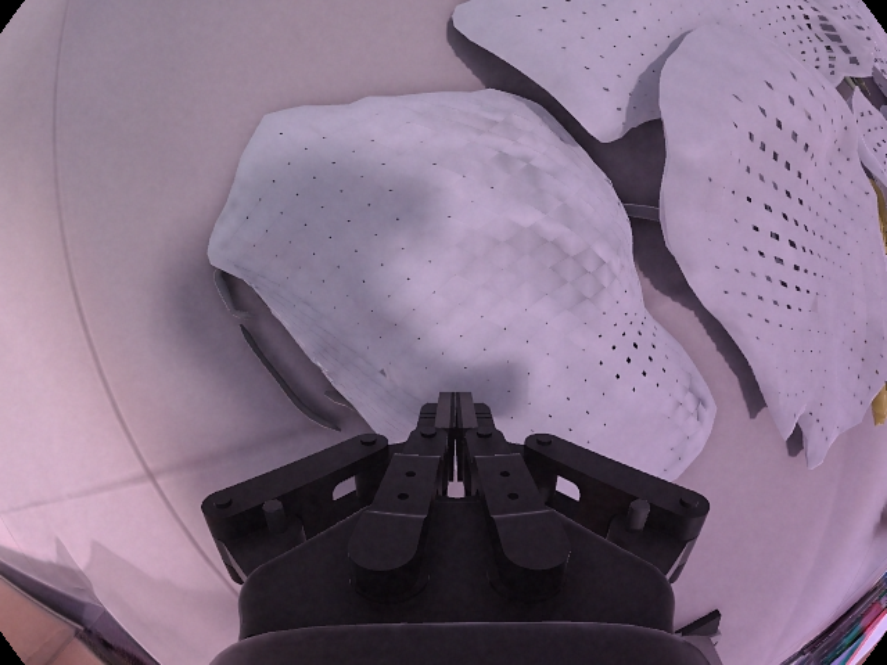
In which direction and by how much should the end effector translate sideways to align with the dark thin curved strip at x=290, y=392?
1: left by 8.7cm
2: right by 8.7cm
1: left by 8.7cm
